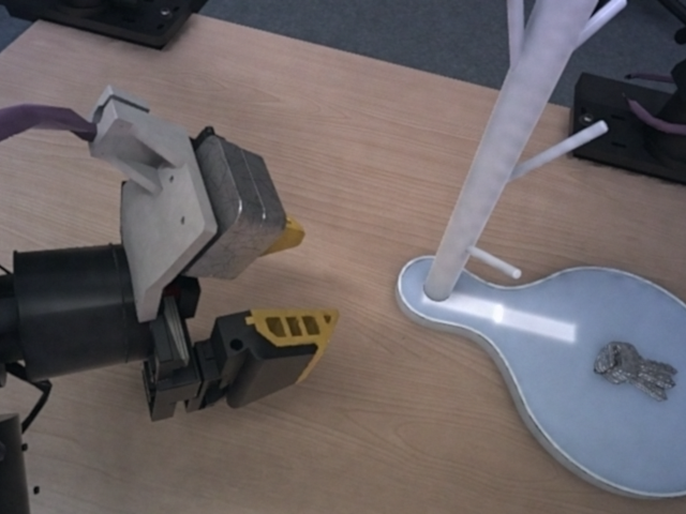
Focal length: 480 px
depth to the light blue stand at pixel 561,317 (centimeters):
36.3
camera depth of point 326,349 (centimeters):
35.3
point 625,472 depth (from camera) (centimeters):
30.6
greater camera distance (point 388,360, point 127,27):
point 127,27
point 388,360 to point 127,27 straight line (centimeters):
43.1
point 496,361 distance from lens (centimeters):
34.9
